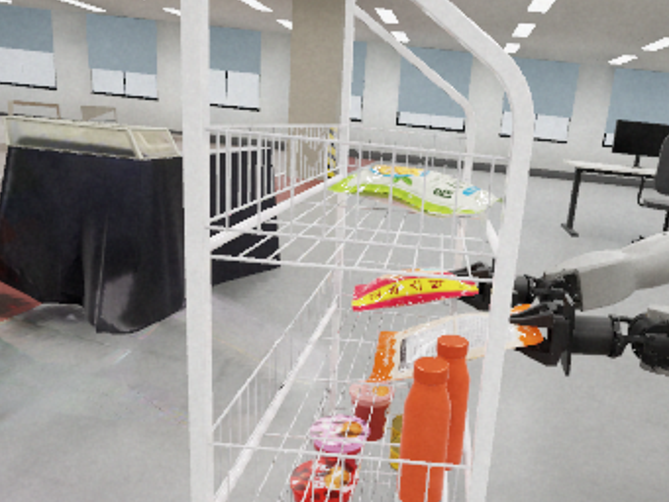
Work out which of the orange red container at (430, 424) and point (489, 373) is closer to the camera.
Closer: point (489, 373)

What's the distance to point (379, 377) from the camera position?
743 millimeters or so.

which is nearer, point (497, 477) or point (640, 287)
I'd say point (640, 287).

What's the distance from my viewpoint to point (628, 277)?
That's 1003 millimeters.

